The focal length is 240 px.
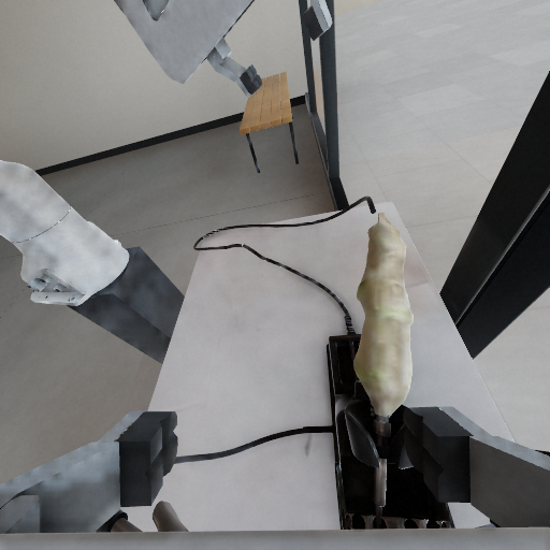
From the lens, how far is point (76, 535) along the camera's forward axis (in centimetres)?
3.4

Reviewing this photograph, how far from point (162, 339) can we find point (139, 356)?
2.643ft

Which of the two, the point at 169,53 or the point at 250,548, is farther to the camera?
the point at 169,53

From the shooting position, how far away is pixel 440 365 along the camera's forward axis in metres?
0.27

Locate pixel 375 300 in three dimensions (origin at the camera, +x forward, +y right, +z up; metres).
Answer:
(0.192, 0.081, -0.020)

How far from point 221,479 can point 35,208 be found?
1.597ft

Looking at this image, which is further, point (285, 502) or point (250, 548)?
point (285, 502)

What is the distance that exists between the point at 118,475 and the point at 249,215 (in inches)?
75.51

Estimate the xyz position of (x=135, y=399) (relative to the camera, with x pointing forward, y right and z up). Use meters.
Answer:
(1.139, -0.661, -0.590)

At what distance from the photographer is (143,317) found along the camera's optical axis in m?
0.56

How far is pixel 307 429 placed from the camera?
22.4 cm

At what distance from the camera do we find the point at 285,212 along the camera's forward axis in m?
1.82

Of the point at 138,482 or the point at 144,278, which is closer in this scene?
the point at 138,482

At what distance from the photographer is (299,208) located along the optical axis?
180.4 cm

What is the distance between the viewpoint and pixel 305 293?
37.7cm

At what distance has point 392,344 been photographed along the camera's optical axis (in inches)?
6.90

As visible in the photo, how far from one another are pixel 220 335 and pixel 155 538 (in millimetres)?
343
